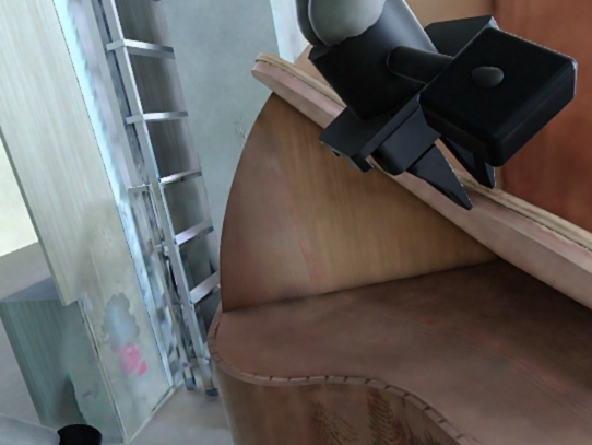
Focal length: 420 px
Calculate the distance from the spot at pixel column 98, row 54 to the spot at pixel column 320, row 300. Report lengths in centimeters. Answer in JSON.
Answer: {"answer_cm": 144.2}
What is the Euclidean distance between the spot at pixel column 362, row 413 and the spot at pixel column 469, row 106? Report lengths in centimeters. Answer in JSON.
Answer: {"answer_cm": 31.4}
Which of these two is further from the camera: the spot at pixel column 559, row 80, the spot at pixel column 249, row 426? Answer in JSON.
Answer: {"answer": "spot at pixel column 249, row 426"}
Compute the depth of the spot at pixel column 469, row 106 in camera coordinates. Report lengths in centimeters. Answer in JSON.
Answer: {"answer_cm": 16.6}
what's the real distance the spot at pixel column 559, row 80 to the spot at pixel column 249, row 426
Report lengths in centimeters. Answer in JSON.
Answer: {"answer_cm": 41.5}
